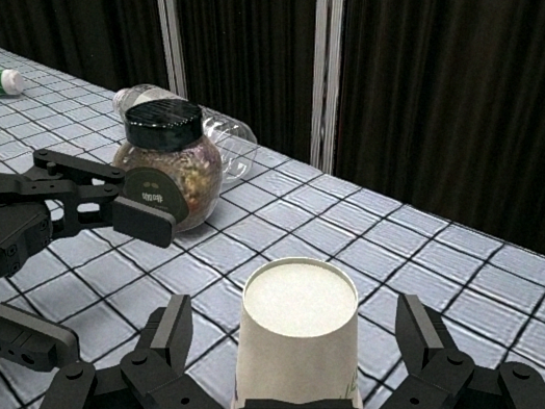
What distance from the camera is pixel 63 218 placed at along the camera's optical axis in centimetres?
28.4

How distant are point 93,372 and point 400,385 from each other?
3.63 inches

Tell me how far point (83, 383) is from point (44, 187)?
0.512ft

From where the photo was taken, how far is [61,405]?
131mm

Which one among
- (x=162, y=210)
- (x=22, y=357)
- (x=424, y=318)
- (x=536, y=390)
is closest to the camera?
(x=536, y=390)

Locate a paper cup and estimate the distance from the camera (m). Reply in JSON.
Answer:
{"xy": [290, 316], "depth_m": 0.204}

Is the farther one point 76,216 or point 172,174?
point 172,174

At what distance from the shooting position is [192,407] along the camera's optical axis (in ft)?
0.404

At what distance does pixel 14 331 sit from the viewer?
0.654 feet

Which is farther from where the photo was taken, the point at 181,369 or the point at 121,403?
the point at 181,369

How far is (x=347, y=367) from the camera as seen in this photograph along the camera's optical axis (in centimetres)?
21.1

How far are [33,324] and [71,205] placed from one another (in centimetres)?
8.8

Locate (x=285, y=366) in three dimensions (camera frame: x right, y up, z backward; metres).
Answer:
(0.006, -0.069, -0.197)

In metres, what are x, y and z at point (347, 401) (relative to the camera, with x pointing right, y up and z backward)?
(0.022, -0.057, -0.134)

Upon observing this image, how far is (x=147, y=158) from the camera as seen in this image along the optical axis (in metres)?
0.369

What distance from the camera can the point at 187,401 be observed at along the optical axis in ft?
0.416

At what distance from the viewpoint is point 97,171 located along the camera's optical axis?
0.294 metres

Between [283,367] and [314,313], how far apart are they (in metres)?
0.027
